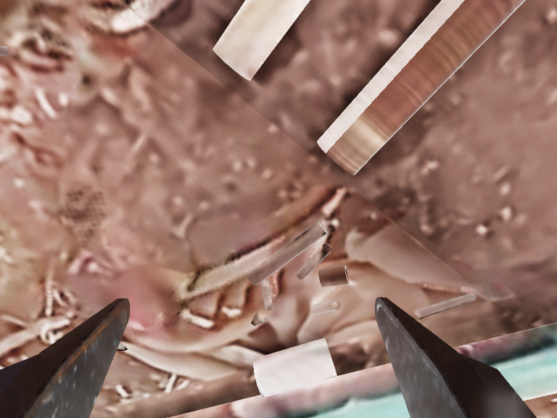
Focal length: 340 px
more distant: the reddish-brown rod at x=427, y=56 or the short white cylinder at x=307, y=372: short white cylinder
point-to-point distance the spot at pixel x=447, y=252–the slim cream rod at x=252, y=29 (inches): 5.9
line length the reddish-brown rod at x=427, y=56 to the spot at pixel x=354, y=96 (inches): 1.3
